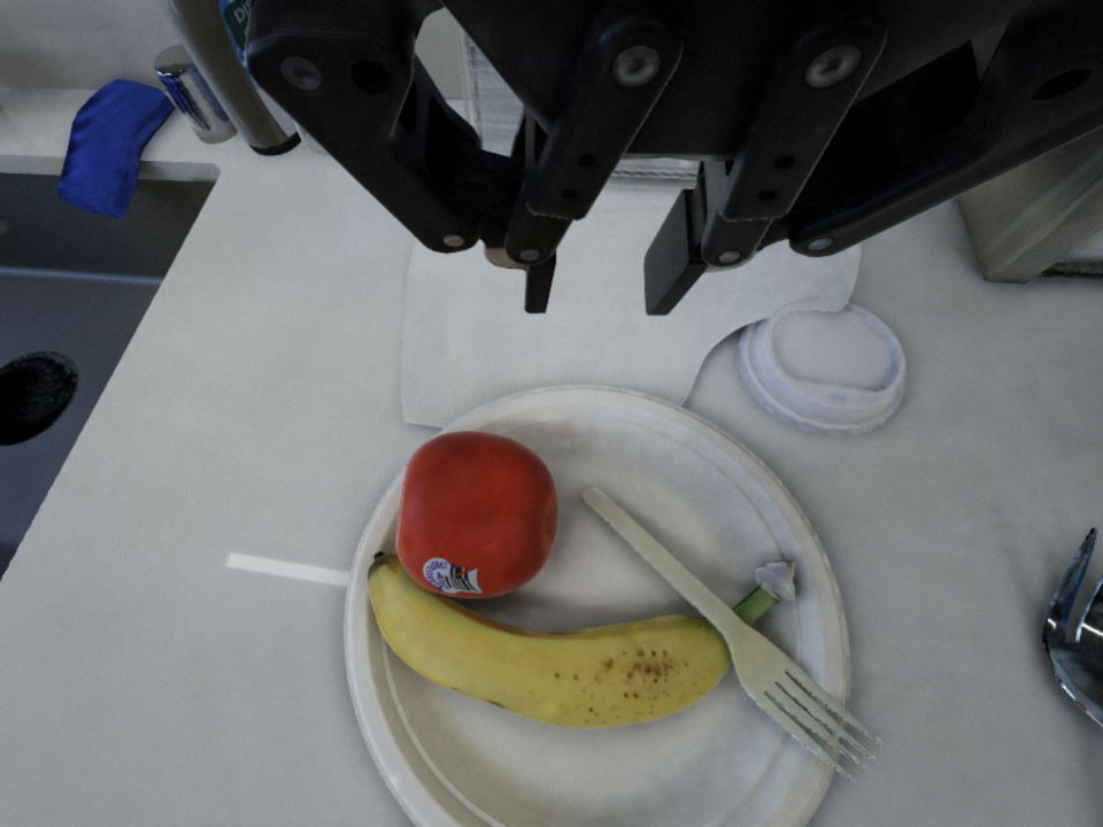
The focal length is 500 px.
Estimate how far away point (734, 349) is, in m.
0.304
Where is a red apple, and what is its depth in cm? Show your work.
Position in the image: (477, 482)
Opposite edges: (468, 598), (488, 433)
Span in the image = √((488 − 468)² + (598 − 433)²) = 166 px
Physical span ≈ 7.1 cm
Depth = focal length × physical span / span in the image = 500 × 7.1 / 166 = 21.4 cm
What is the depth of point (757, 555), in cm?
24.4
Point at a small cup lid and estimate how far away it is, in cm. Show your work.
Position in the image: (815, 355)
Opposite edges: (822, 311), (822, 435)
Span in the image = 435 − 311 = 124 px
Physical span ≈ 7.4 cm
Depth = focal length × physical span / span in the image = 500 × 7.4 / 124 = 29.8 cm
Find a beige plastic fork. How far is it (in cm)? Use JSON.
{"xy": [760, 674], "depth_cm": 21.3}
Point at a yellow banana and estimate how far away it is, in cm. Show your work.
Position in the image: (537, 686)
Opposite edges: (377, 620), (713, 688)
Span in the image = √((713 − 377)² + (688 − 620)²) = 343 px
Physical span ≈ 14.7 cm
Depth = focal length × physical span / span in the image = 500 × 14.7 / 343 = 21.4 cm
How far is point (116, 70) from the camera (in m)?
0.451
